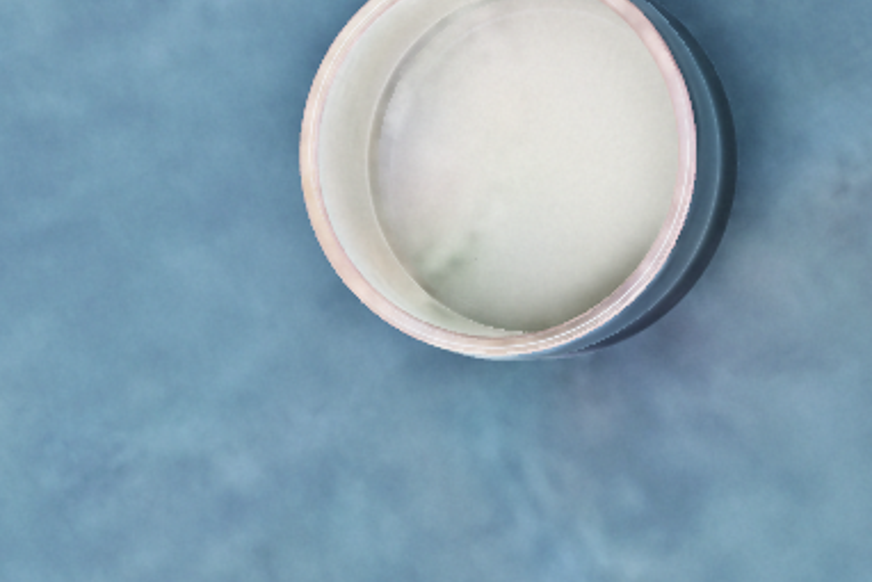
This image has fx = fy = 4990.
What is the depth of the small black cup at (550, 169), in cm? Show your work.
True size ≈ 6.5 cm
Opposite edges: (310, 89), (728, 228)
Size in pixels = √((728 - 310)² + (228 - 89)²) = 441 px
Distance from the camera = focal length × true size / size in pixels = 4990 × 6.5 / 441 = 73.5 cm
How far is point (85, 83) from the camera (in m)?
0.74
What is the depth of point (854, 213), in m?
0.72
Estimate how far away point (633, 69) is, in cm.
72.1
